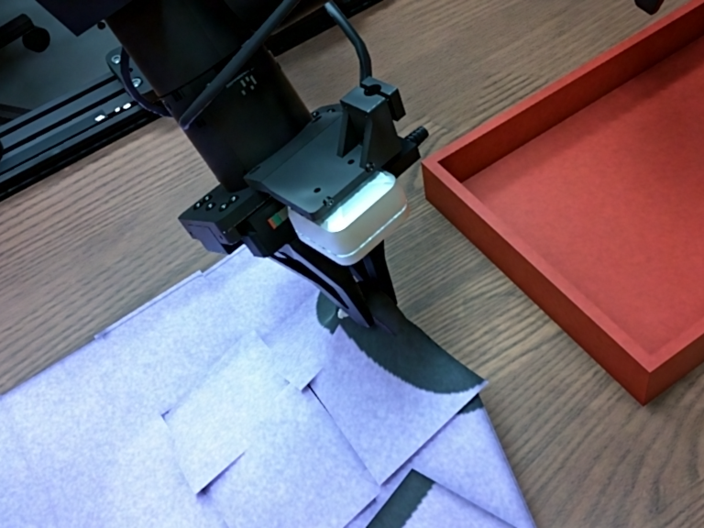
Along the camera's viewing axis, point (102, 461) is 56.5 cm out.
The red container at (679, 239) appears at a camera distance of 60.8 cm.
Between point (192, 255) and point (16, 47), the object deeper in the scene is point (16, 47).
Point (227, 298) lies at roughly 62.5 cm from the camera.
Measured from the camera, point (62, 246) is 69.4 cm away.
Along the camera's viewing axis, point (118, 503) is 54.3 cm out.
